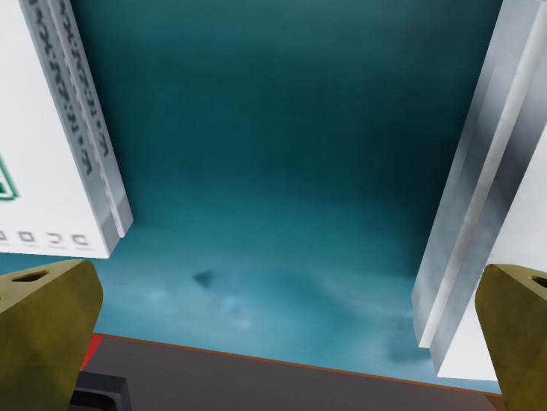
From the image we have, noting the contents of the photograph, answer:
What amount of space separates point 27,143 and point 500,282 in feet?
0.491

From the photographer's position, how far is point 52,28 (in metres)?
0.123

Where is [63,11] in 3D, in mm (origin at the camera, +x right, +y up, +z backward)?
(-69, 64, -128)

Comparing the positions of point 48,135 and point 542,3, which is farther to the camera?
point 48,135

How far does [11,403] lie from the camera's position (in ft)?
0.234

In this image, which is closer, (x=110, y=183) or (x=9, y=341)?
(x=9, y=341)

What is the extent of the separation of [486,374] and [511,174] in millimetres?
88

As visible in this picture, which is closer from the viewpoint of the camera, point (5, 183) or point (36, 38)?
point (36, 38)

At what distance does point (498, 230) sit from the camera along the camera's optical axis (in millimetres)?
108

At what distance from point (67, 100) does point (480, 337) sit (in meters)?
0.164

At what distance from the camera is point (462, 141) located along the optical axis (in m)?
0.132

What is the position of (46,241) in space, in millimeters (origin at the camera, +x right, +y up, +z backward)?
(-95, -15, -165)

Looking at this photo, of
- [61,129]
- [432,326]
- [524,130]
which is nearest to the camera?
[524,130]

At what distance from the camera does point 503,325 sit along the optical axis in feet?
0.275

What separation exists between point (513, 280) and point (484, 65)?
0.234ft

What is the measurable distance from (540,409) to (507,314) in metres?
0.018

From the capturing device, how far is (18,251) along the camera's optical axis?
0.557 ft

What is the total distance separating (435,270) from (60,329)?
0.407 ft

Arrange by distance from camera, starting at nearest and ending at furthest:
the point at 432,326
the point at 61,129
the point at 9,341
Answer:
the point at 9,341, the point at 61,129, the point at 432,326

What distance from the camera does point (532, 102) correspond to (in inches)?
3.69

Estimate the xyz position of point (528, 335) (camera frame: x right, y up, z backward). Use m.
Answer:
(0.049, -0.025, -0.075)

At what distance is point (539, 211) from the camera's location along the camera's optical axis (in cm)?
10.2

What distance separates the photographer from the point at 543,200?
0.329 feet
